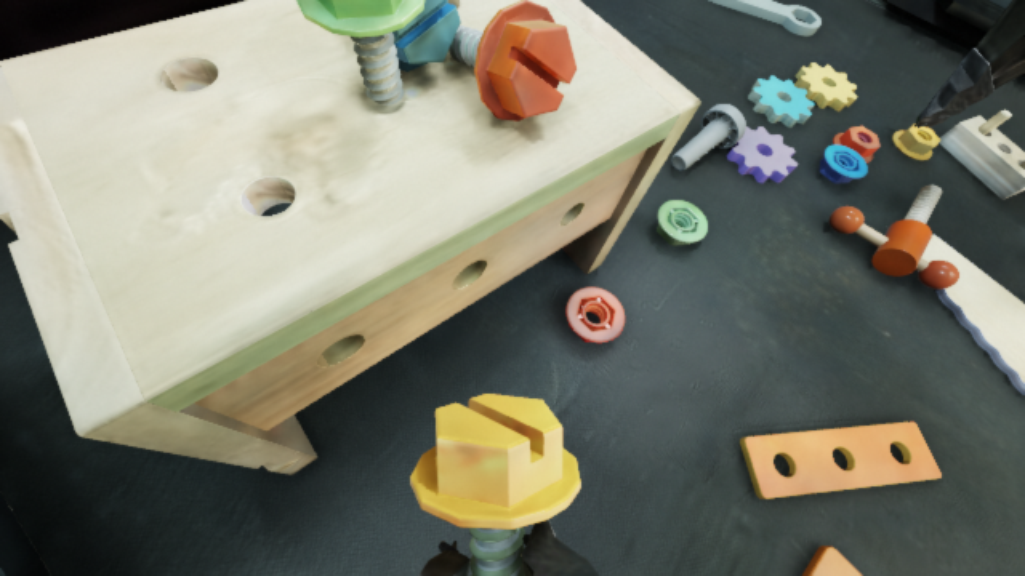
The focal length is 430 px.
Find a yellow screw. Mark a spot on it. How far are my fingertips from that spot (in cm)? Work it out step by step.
Where the fingertips would meet: at (497, 546), depth ≈ 9.2 cm
Yellow screw: at (521, 456), depth ≈ 7.5 cm
Forward = object depth - fingertip depth = 7.5 - 9.2 = -1.7 cm
Right of the fingertips ≈ 0.5 cm
Down from the fingertips ≈ -2.6 cm
Total distance = √(forward² + right² + down²) = √((-1.7)² + 0.5² + (-2.6)²) = 3.1 cm
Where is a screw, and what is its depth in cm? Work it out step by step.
Location: (532, 66)
Opposite edges: (477, 81), (570, 41)
Apparent size = √((570 - 477)² + (81 - 41)²) = 101 px
True size ≈ 3.0 cm
Depth = focal length × true size / apparent size = 430 × 3.0 / 101 = 12.8 cm
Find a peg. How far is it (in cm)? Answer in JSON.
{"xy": [731, 127], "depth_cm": 32.1}
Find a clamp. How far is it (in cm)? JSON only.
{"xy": [896, 250], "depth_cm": 28.6}
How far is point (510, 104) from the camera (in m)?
0.13
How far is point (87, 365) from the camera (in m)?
0.09
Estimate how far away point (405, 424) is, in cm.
21.7
